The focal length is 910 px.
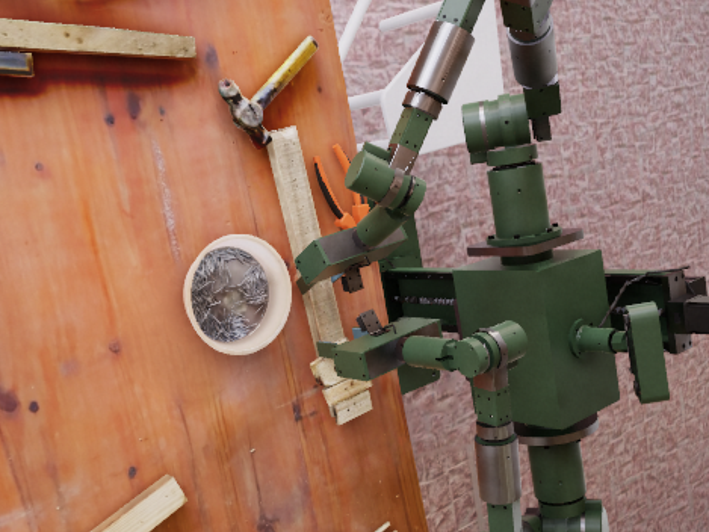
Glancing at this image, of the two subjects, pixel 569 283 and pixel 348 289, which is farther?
pixel 569 283

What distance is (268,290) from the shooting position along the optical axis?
1.381 metres

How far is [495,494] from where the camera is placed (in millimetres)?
1232

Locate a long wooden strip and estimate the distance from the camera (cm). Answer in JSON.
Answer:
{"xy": [298, 227], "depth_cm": 139.7}

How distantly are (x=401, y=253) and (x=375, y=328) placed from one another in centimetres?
92.0

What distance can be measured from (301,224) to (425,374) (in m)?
0.998

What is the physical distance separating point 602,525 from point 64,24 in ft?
3.895

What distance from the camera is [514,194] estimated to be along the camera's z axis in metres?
1.504

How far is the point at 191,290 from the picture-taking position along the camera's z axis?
4.267ft

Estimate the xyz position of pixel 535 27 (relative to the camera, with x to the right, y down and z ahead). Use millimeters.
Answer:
(247, -324, 1250)

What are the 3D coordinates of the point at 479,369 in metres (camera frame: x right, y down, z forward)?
(0.163, 0.135, 1.174)

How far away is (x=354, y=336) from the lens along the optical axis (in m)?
1.444

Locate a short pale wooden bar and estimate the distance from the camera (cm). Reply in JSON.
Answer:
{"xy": [154, 510], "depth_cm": 124.8}

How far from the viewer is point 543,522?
5.309 ft

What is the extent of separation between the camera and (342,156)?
1.459 meters

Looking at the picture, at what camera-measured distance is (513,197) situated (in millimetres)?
1506

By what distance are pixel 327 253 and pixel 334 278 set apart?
16.6cm

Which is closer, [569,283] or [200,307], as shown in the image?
[200,307]

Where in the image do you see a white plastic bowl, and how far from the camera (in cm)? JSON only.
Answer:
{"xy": [251, 339], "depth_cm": 134.8}

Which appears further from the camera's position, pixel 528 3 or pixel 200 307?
pixel 200 307
